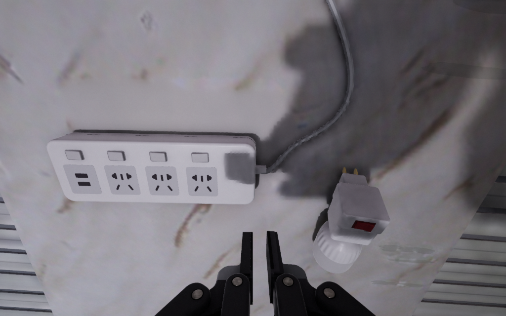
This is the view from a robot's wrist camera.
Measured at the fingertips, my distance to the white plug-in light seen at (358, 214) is 99 mm.
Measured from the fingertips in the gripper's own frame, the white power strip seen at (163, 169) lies 97 mm left, 23 mm up and 81 mm forward.
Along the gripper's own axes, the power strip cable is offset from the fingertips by 81 mm right, 144 mm up and 94 mm forward.
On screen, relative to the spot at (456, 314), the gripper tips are higher.
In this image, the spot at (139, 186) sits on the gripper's left.
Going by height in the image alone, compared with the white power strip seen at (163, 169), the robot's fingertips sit lower.
